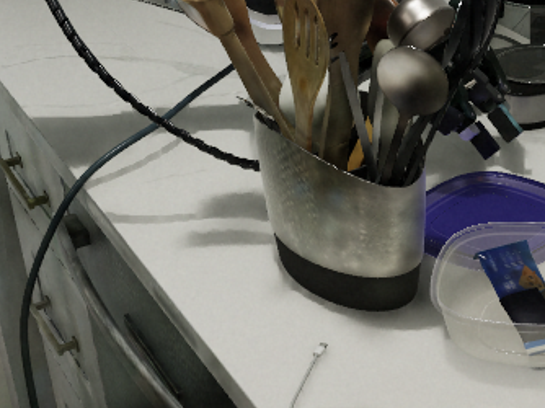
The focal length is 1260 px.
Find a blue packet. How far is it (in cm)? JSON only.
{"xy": [524, 283], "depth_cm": 109.2}
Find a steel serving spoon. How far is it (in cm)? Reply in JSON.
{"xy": [408, 64], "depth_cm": 100.8}
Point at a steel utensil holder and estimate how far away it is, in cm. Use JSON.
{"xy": [345, 242], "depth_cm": 108.3}
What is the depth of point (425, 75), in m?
1.01
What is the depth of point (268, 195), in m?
1.15
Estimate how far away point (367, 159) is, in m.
1.08
